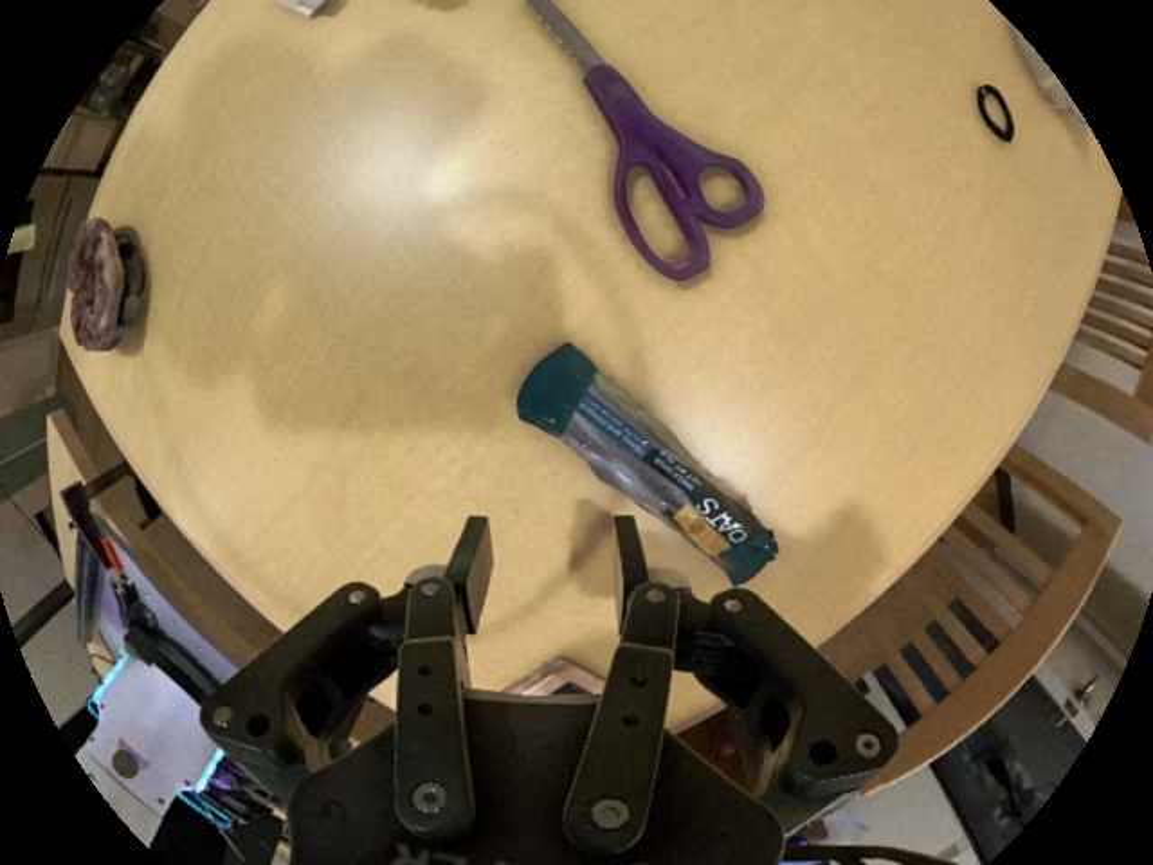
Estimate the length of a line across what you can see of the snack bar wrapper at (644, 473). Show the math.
Actual span ≈ 4.0 cm
Edge pixels: (625, 496), (677, 436)
Apparent span = √((677 - 625)² + (496 - 436)²) = 79 px
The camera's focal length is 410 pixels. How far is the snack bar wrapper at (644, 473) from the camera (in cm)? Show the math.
Distance from the camera = focal length · actual span / apparent span = 410 · 4.0 / 79 = 20.8 cm
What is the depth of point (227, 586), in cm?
123.4
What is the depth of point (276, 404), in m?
0.201
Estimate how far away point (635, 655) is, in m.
0.071
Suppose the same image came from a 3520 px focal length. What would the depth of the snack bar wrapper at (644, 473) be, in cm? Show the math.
Distance from the camera = focal length · actual span / apparent span = 3520 · 4.0 / 79 = 178.2 cm
